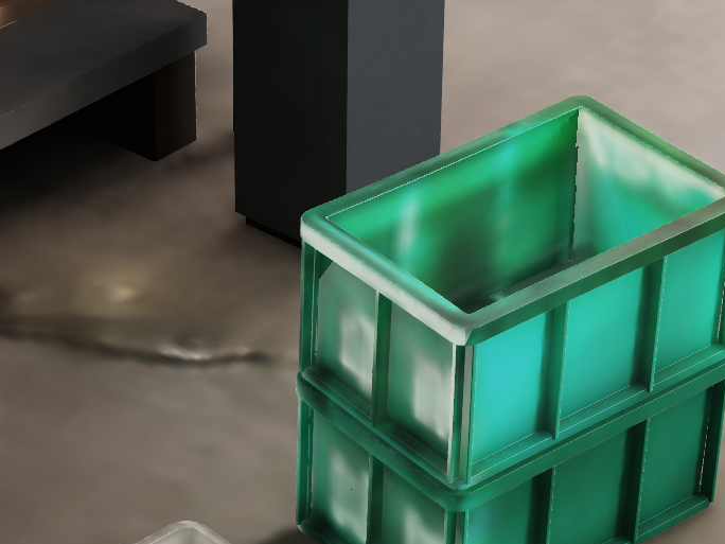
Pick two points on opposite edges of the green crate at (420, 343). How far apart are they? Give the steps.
True span ≈ 24.1 cm
Edge pixels: (466, 143), (588, 427)
Span in pixels = √((588 − 466)² + (427 − 143)²) = 309 px
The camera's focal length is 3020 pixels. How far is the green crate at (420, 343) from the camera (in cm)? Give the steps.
Depth = focal length × true span / span in pixels = 3020 × 24.1 / 309 = 235.5 cm
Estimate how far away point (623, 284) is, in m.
2.223
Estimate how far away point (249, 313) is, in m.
2.652
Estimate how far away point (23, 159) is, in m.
2.866
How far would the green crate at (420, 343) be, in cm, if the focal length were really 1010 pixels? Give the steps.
Depth = focal length × true span / span in pixels = 1010 × 24.1 / 309 = 78.8 cm
